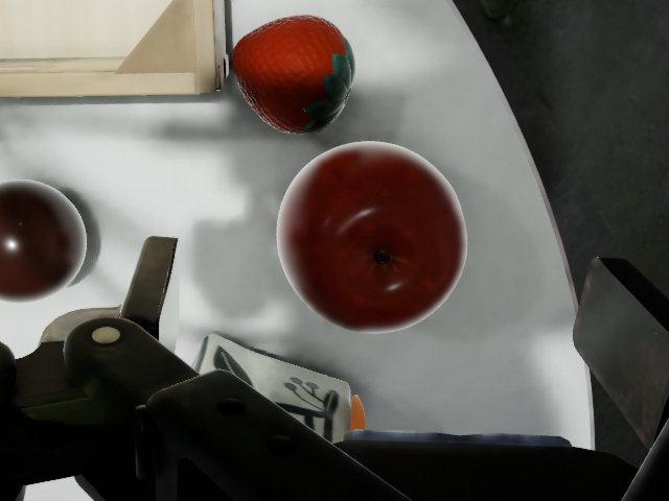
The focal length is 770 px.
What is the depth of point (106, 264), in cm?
35.9
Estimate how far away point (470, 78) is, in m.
0.327
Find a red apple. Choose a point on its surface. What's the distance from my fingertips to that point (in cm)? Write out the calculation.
Where the fingertips would meet: pixel (373, 257), depth ≈ 17.3 cm
Red apple: pixel (406, 227), depth ≈ 27.3 cm
Forward = object depth − fingertip depth = 27.3 − 17.3 = 10.0 cm
Right of the fingertips ≈ 2.5 cm
Down from the fingertips ≈ -1.0 cm
Straight-line distance = √(forward² + right² + down²) = √(10.0² + 2.5² + (-1.0)²) = 10.4 cm
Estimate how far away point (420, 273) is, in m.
0.278
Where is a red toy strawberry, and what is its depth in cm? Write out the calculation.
Location: (287, 85)
Edges: (272, 21), (325, 128)
Size in the image = √((325 − 272)² + (128 − 21)²) = 119 px
Actual size ≈ 4.5 cm
Depth = focal length × actual size / size in the image = 770 × 4.5 / 119 = 29.1 cm
